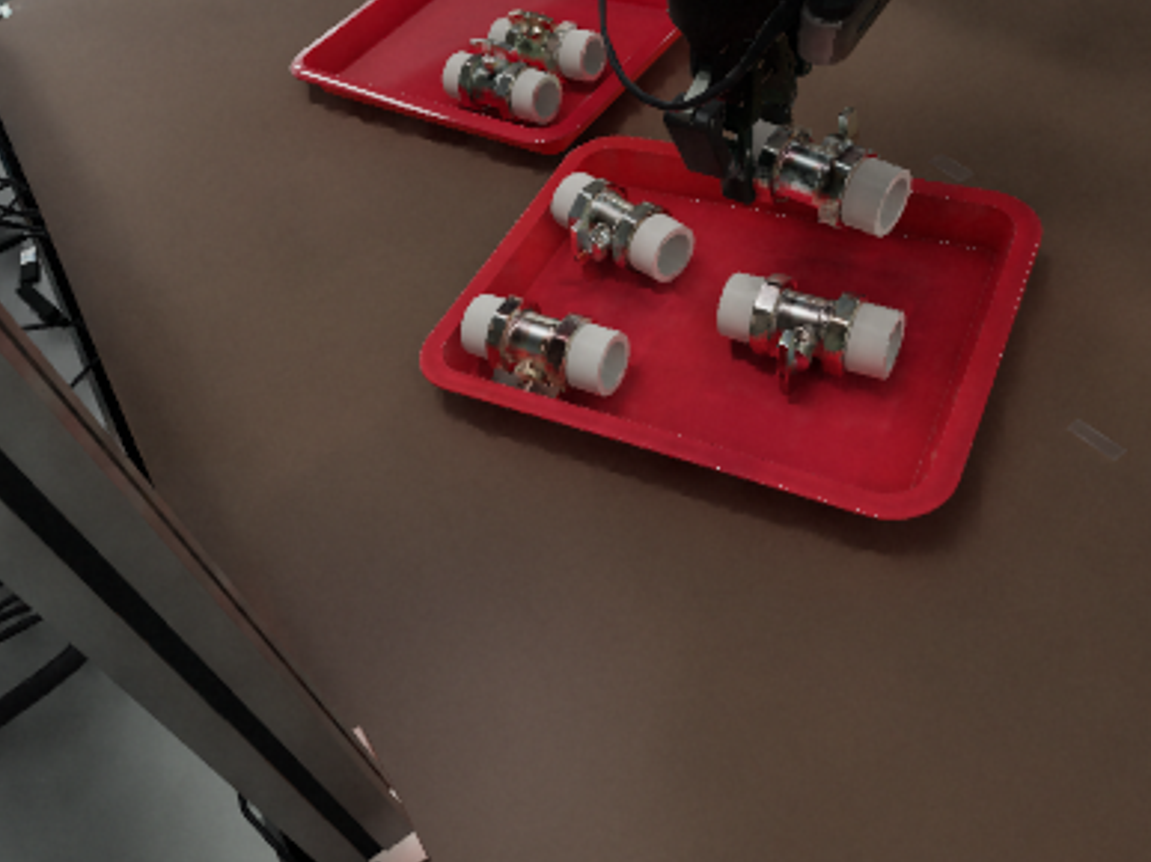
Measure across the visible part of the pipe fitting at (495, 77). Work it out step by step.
Physical span ≈ 10.4 cm
Edges: (449, 62), (561, 99)
Apparent span = sqrt((561 - 449)^2 + (99 - 62)^2) = 118 px
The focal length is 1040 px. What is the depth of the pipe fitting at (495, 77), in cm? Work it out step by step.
Depth = focal length * physical span / apparent span = 1040 * 10.4 / 118 = 91.7 cm
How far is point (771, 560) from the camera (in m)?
0.549
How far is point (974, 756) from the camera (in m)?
0.461
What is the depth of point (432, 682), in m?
0.541
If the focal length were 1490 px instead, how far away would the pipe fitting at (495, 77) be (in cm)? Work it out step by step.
Depth = focal length * physical span / apparent span = 1490 * 10.4 / 118 = 131.3 cm
